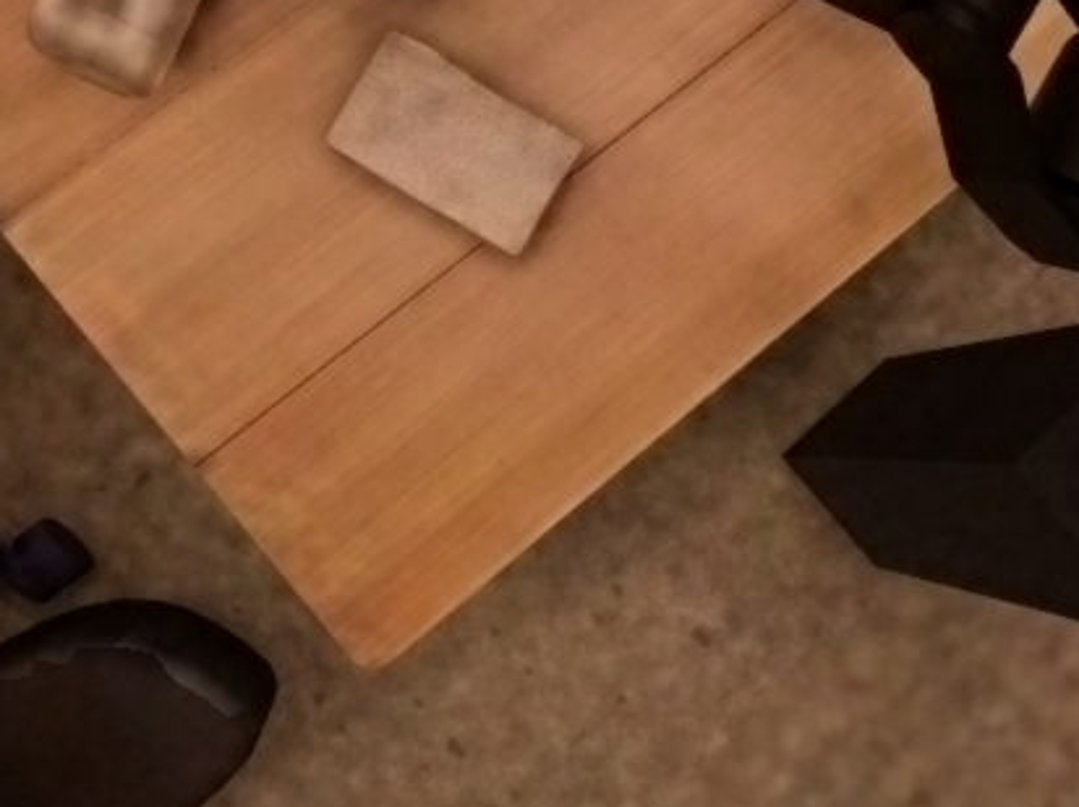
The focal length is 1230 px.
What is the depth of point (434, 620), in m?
0.634
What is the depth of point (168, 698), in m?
0.846
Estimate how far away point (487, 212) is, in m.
0.634
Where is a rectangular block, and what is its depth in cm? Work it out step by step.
Pixel: (448, 142)
Edge pixels: (355, 85), (548, 201)
Apparent size = √((548 - 355)² + (201 - 85)²) = 225 px
True size ≈ 11.4 cm
Depth = focal length · true size / apparent size = 1230 · 11.4 / 225 = 62.3 cm
